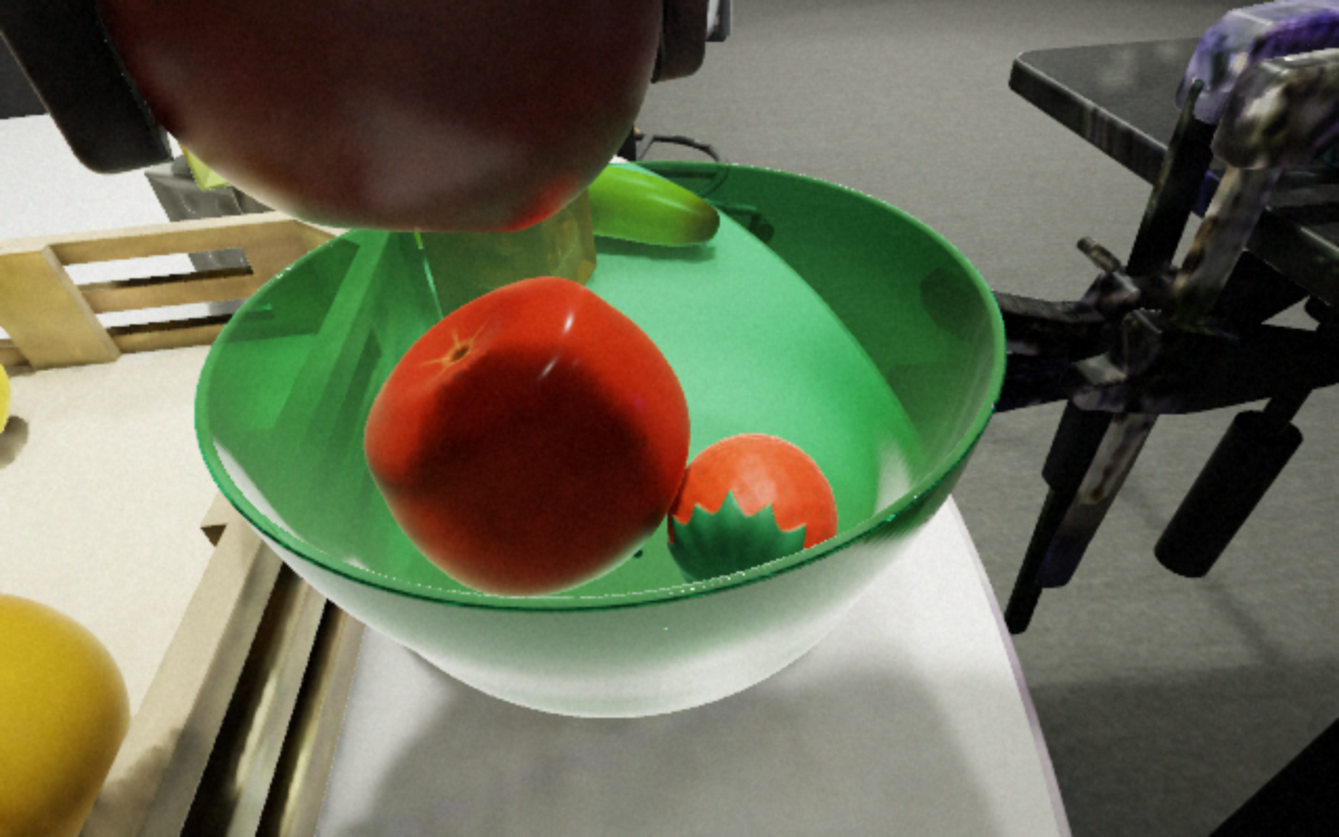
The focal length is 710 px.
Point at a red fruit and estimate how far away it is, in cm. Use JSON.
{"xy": [524, 490], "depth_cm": 13.9}
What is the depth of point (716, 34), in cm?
150.2
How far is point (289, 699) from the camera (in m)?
0.142
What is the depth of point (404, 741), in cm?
16.4
